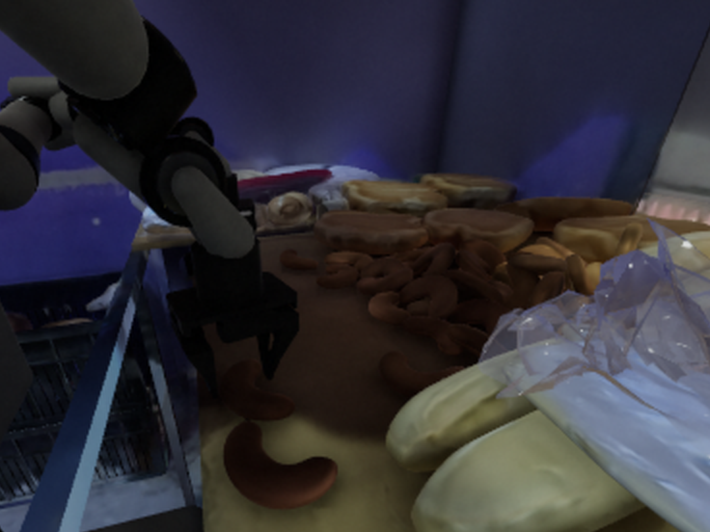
In camera coordinates, the surface at 228,313 has a depth of 28 cm.
Of the surface at 464,193 and the clear plastic bag near 689,301, the one in front from the camera's view is the clear plastic bag near 689,301.
The real-world distance between the surface at 228,313 and the clear plastic bag near 689,301 is approximately 28 cm.
